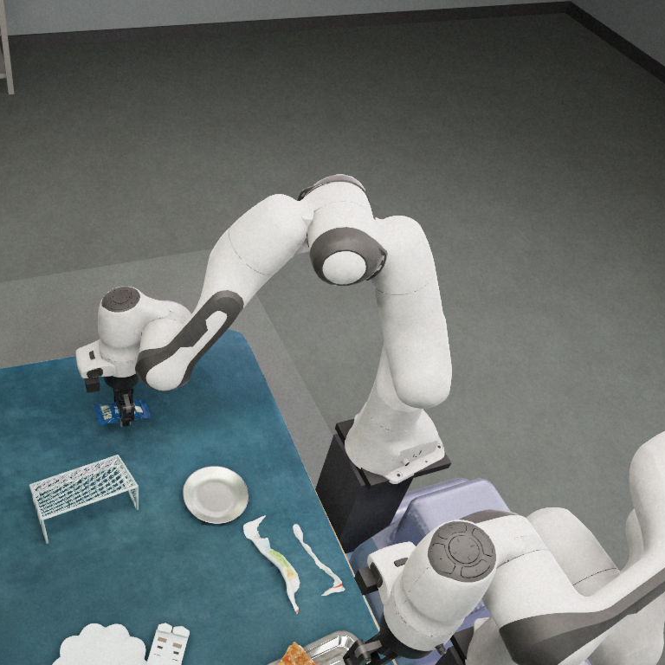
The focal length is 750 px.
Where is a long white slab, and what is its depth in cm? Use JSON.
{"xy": [168, 650], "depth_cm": 132.4}
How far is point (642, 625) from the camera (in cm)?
103.0
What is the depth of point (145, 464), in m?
1.597
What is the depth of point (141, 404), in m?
1.640
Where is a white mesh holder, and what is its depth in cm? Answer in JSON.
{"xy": [31, 488], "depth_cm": 147.8}
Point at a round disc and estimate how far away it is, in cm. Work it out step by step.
Pixel: (209, 500)
Edge pixels: (182, 494), (248, 494)
Size in the image = 248 − 182 = 66 px
Real size ≈ 13.6 cm
Distance from the camera = focal length × real size / size in the image = 750 × 13.6 / 66 = 154.5 cm
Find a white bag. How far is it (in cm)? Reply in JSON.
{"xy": [282, 566], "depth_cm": 144.4}
